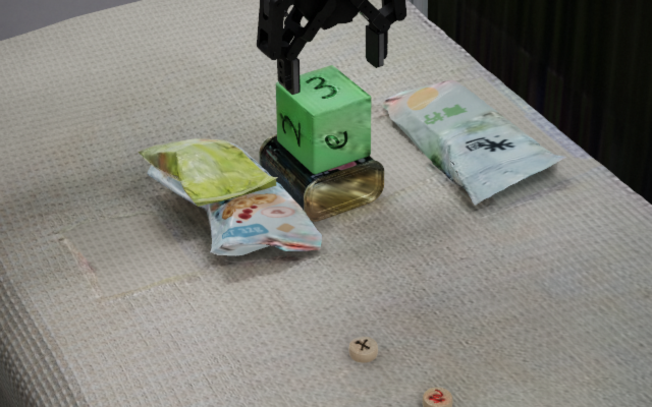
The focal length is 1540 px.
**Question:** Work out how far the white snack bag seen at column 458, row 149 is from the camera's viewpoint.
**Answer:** The image puts the white snack bag seen at column 458, row 149 at a depth of 1.55 metres.

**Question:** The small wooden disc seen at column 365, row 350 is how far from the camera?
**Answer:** Relative to the camera, the small wooden disc seen at column 365, row 350 sits at a depth of 1.33 metres.

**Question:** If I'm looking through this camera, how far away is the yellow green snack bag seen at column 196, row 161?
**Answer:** The range from the camera to the yellow green snack bag seen at column 196, row 161 is 1.44 metres.

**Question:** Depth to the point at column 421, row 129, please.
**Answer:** The distance from the camera to the point at column 421, row 129 is 1.60 metres.

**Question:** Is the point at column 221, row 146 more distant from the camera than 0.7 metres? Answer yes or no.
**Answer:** Yes.

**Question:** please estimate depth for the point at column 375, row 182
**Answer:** Looking through the camera, the point at column 375, row 182 is about 1.52 metres away.

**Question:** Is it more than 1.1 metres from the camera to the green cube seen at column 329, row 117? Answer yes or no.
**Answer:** Yes.

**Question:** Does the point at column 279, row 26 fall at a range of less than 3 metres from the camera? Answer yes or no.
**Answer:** Yes.

